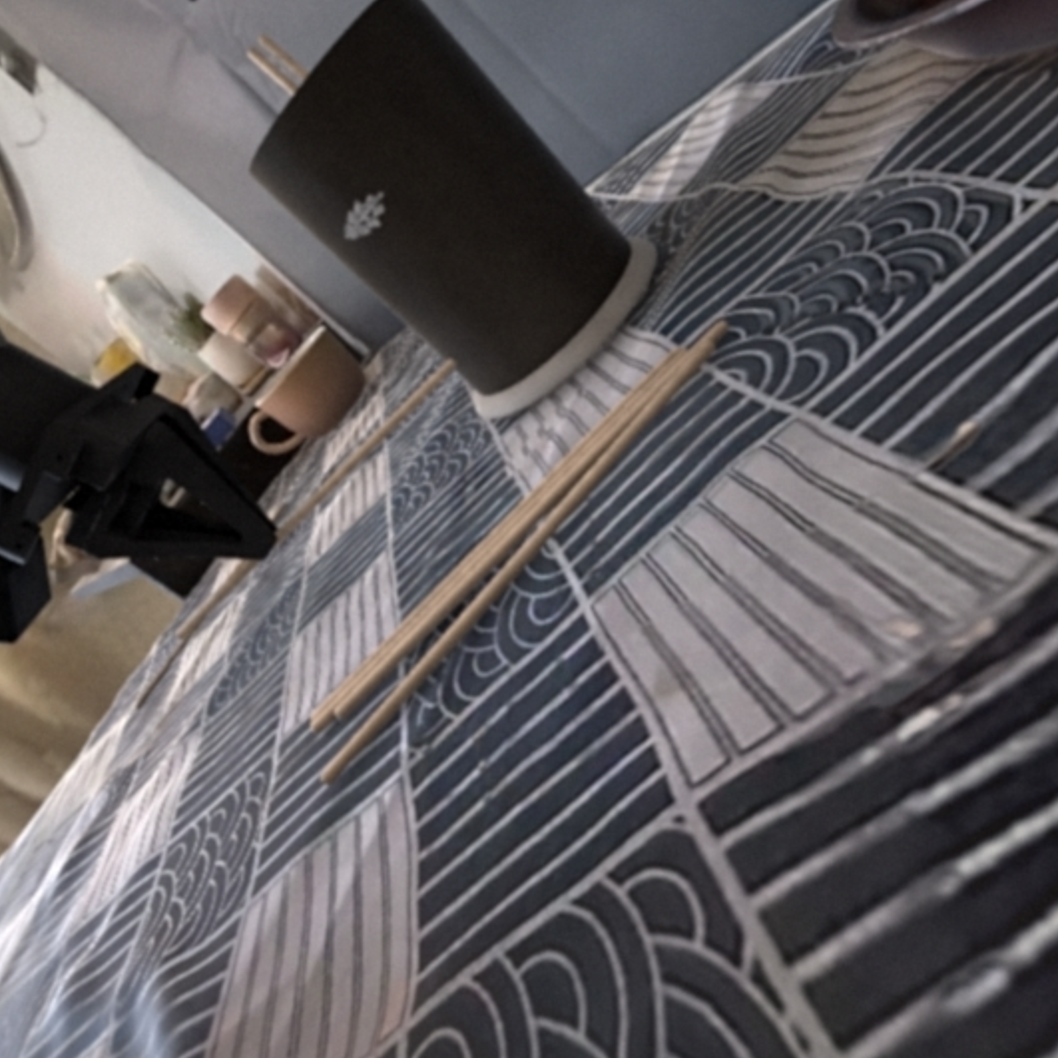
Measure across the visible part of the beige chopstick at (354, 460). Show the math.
Physical size ≈ 12.0 cm
Edges: (277, 538), (454, 361)
Size in the image = sqrt((454 - 277)^2 + (538 - 361)^2) = 250 px
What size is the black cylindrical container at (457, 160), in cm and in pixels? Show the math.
Physical size ≈ 16.3 cm
Edges: (316, 65), (593, 354)
Size in the image = sqrt((593 - 316)^2 + (354 - 65)^2) = 400 px
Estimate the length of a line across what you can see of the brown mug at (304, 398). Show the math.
Physical size ≈ 13.1 cm
Edges: (258, 446), (350, 353)
Size in the image = sqrt((350 - 258)^2 + (446 - 353)^2) = 131 px
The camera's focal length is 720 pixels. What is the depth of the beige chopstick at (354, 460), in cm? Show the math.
Depth = focal length * physical size / size in the image = 720 * 12.0 / 250 = 34.6 cm
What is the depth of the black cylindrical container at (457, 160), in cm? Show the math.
Depth = focal length * physical size / size in the image = 720 * 16.3 / 400 = 29.3 cm
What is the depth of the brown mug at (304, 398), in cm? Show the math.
Depth = focal length * physical size / size in the image = 720 * 13.1 / 131 = 72.0 cm
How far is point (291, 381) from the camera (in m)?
0.669
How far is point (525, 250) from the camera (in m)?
0.312
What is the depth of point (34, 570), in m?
0.359
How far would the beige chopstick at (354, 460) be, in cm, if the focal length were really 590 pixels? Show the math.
Depth = focal length * physical size / size in the image = 590 * 12.0 / 250 = 28.3 cm
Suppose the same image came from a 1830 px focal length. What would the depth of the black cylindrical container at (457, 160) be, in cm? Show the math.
Depth = focal length * physical size / size in the image = 1830 * 16.3 / 400 = 74.6 cm
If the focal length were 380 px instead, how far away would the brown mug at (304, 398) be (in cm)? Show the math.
Depth = focal length * physical size / size in the image = 380 * 13.1 / 131 = 38.0 cm
